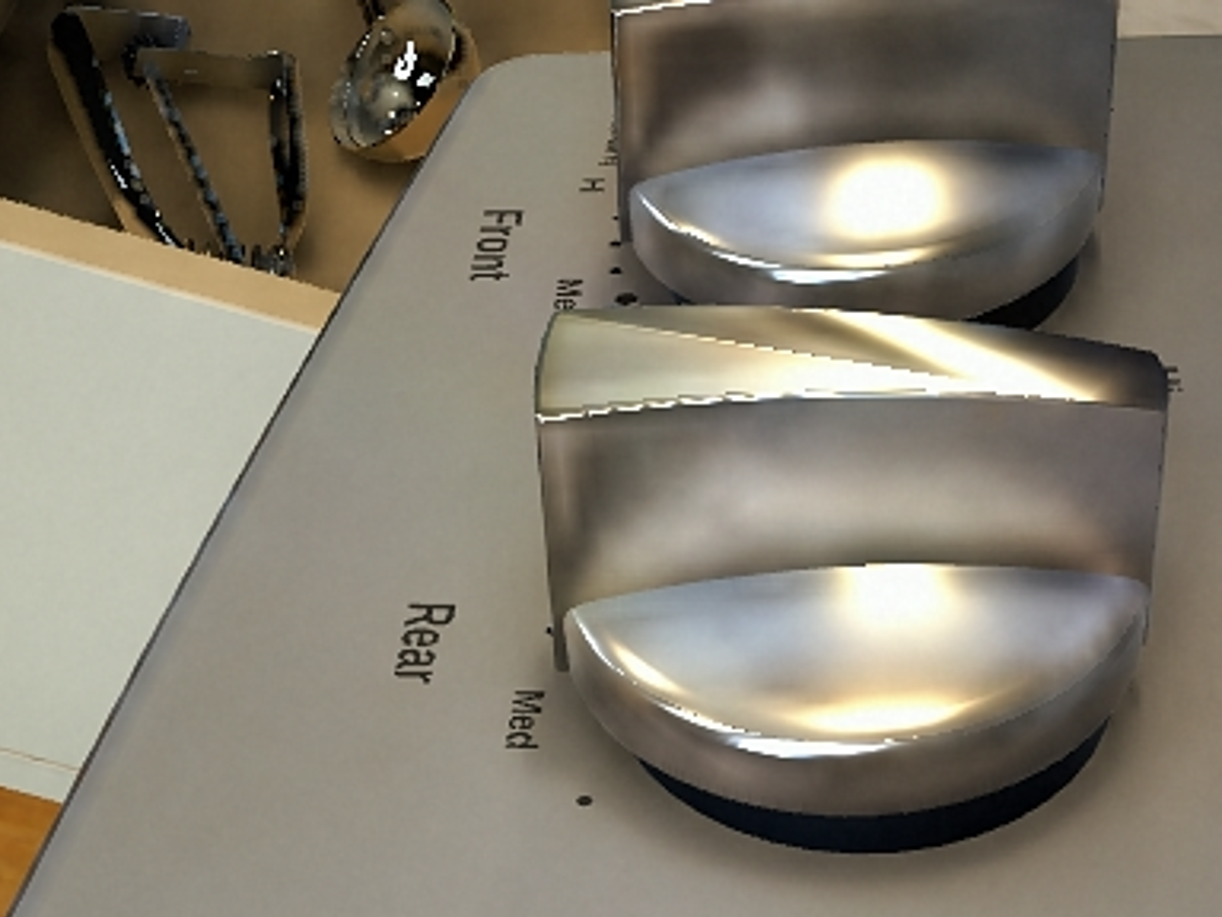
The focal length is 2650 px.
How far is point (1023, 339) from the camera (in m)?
0.224
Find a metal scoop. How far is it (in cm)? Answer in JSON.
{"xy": [81, 46], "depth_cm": 62.4}
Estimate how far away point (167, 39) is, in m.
0.653
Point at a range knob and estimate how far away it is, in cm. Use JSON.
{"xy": [930, 612], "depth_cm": 22.6}
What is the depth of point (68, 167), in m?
0.622
